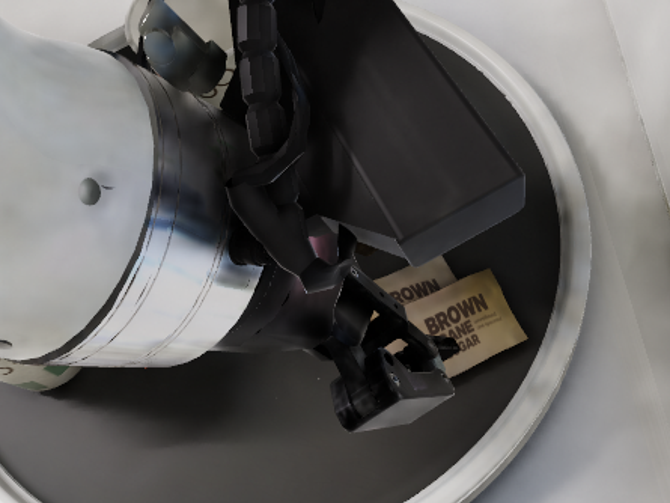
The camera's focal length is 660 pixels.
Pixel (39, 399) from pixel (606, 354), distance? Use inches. 13.9
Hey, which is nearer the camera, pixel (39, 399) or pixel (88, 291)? pixel (88, 291)
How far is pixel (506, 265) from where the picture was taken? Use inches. 16.6
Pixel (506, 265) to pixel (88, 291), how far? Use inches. 12.4
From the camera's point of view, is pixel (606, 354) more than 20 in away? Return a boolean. False
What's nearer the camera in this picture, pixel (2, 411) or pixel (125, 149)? pixel (125, 149)
